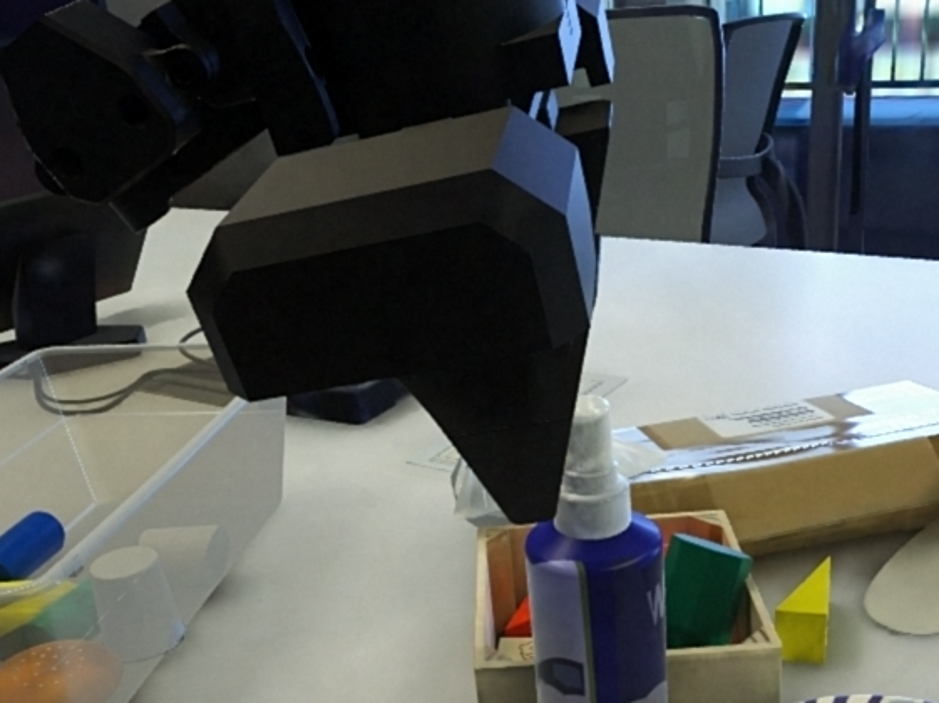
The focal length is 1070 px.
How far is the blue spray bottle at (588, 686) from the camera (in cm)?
41.8
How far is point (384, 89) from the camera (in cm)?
20.8
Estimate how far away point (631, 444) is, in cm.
67.1
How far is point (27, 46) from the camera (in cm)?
19.5
